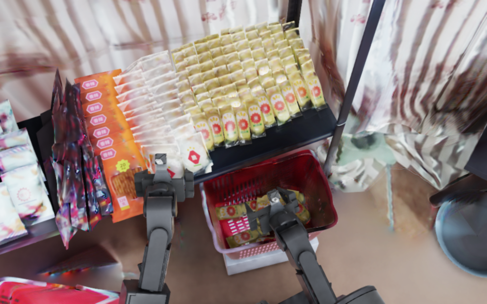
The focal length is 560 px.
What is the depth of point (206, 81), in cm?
155.1
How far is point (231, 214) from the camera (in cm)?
178.2
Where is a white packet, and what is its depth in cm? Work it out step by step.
Pixel: (20, 184)
Edges: (17, 168), (37, 223)
Apparent size = √((37 - 17)² + (223 - 168)²) = 59 px
Real size ≈ 15.4 cm
Distance = focal length · real size / apparent size = 560 · 15.4 / 59 = 146.2 cm
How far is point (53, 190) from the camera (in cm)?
144.7
